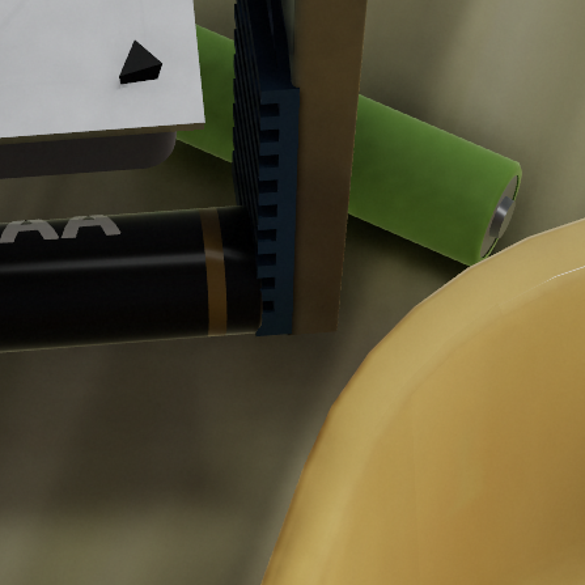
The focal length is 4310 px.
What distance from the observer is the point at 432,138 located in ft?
1.739

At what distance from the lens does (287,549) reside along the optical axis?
444 mm

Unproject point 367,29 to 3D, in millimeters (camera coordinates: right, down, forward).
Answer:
(10, -34, 554)

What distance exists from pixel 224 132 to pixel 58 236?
67mm

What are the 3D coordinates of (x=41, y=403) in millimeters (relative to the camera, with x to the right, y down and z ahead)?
(-31, 14, 523)

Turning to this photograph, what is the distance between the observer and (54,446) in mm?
520

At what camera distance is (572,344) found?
1.550 feet

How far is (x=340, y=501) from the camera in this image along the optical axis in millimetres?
447

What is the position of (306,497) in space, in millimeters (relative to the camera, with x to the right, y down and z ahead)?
(1, 21, 447)

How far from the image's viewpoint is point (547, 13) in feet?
1.827

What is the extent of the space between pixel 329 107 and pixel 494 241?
9.3 centimetres

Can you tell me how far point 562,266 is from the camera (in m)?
0.464

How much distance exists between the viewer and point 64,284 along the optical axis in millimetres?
468

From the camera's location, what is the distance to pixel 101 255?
1.537 ft
